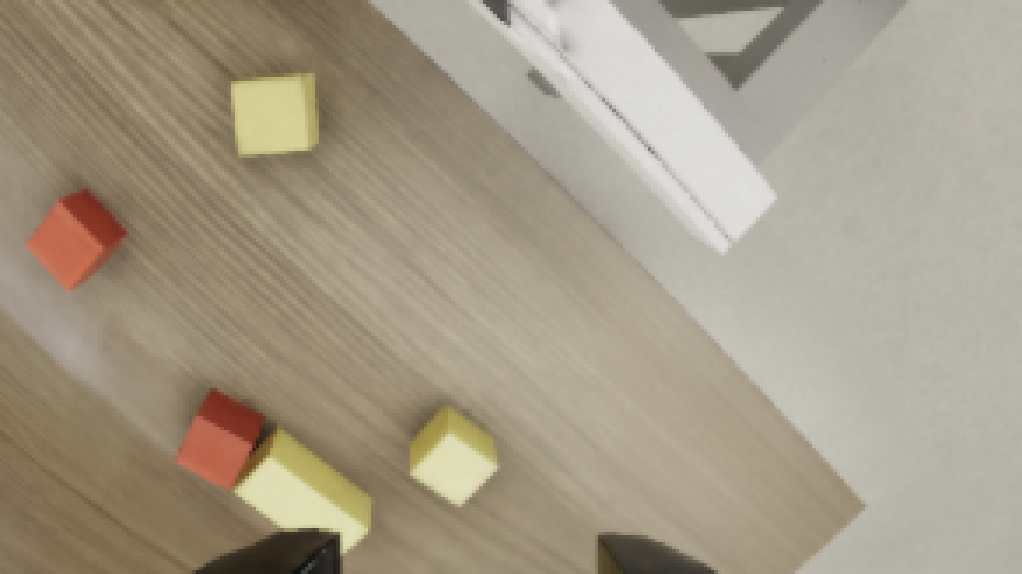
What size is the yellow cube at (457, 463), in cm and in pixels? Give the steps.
Actual size: about 3.7 cm
Edges: (423, 429), (480, 485)
Apparent size = sqrt((480 - 423)^2 + (485 - 429)^2) = 80 px
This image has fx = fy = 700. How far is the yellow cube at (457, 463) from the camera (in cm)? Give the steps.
Distance from the camera = focal length * actual size / apparent size = 700 * 3.7 / 80 = 32.4 cm
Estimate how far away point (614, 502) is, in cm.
34.5
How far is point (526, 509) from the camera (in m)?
0.341
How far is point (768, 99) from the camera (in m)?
0.348
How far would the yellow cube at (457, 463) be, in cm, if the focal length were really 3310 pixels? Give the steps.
Distance from the camera = focal length * actual size / apparent size = 3310 * 3.7 / 80 = 153.1 cm
